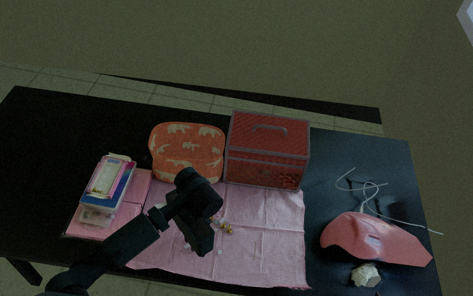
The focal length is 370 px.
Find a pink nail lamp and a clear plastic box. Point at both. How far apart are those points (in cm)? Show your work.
Pink nail lamp: at (346, 234), depth ≈ 95.6 cm
Clear plastic box: at (100, 218), depth ≈ 98.6 cm
Difference across the image ≈ 64.0 cm
Depth difference = 98.6 - 95.6 = 3.0 cm
Total distance = sqrt(difference across the image^2 + depth difference^2) = sqrt(64.0^2 + 3.0^2) = 64.1 cm
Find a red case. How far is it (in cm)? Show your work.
Location: (247, 151)
Edges: (225, 145), (309, 157)
Apparent size = sqrt((309 - 225)^2 + (157 - 145)^2) = 85 px
Real size ≈ 22.7 cm
Depth = focal length * real size / apparent size = 370 * 22.7 / 85 = 98.8 cm
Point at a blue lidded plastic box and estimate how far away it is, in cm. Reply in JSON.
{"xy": [113, 203], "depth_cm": 98.1}
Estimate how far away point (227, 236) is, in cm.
100.8
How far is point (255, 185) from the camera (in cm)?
111.3
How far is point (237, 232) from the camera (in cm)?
101.7
